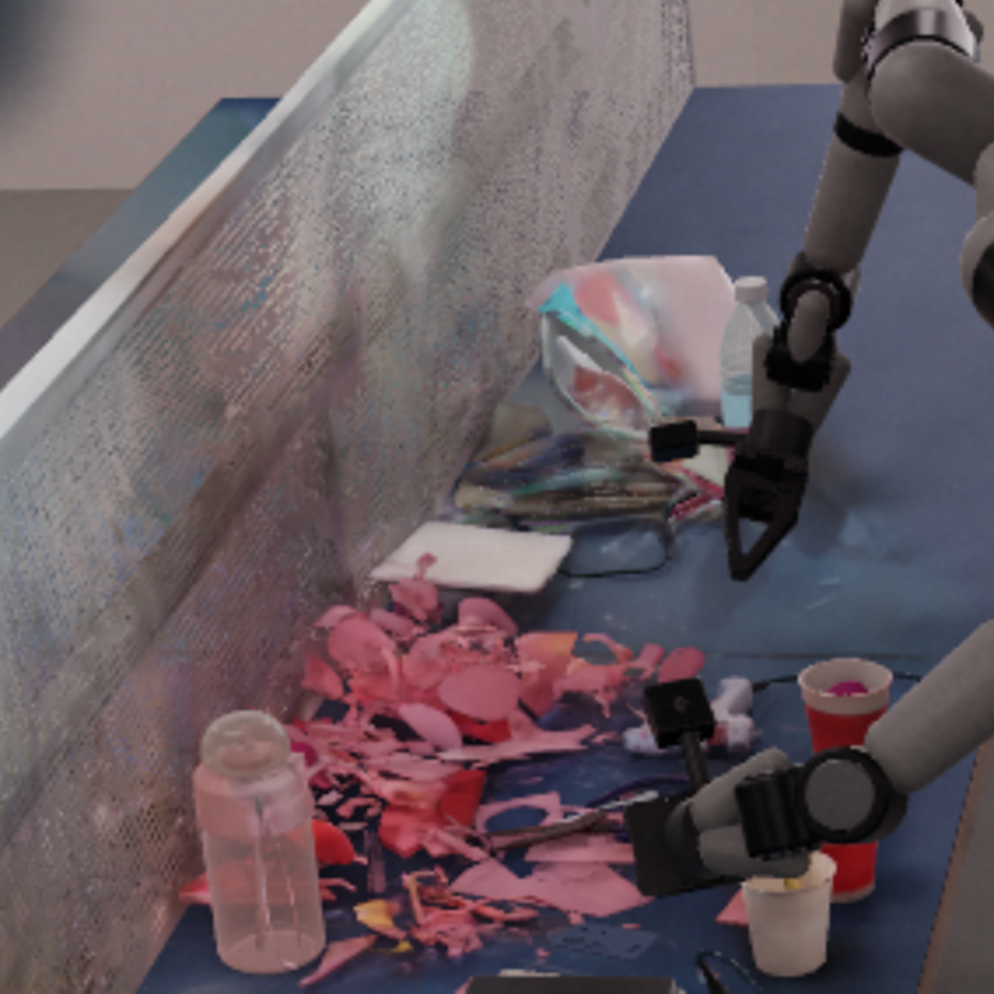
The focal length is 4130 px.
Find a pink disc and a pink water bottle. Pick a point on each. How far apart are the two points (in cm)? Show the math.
Pink disc: at (474, 687), depth ≈ 350.9 cm
Pink water bottle: at (239, 876), depth ≈ 313.1 cm
Gap in the image plane ≈ 22.2 cm
Depth gap = 350.9 - 313.1 = 37.8 cm
Straight-line distance = √(gap in the image plane² + depth gap²) = √(22.2² + 37.8²) = 43.8 cm
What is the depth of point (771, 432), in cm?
357.1
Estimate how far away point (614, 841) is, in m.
3.32
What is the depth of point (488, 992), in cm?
306.3
